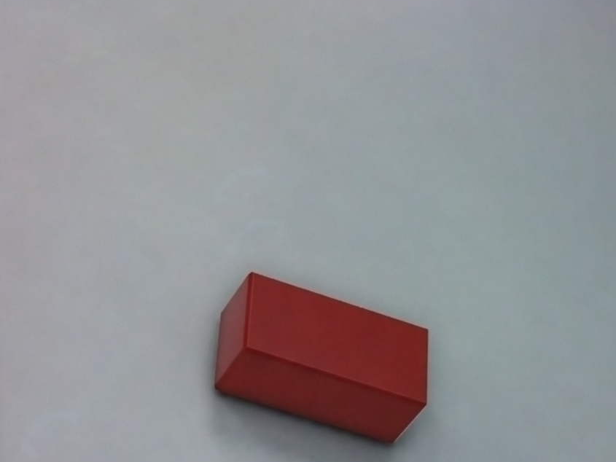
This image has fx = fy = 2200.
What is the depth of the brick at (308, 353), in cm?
43.6
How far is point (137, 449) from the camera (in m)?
0.418
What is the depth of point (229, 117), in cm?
47.7
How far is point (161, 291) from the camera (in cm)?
44.2
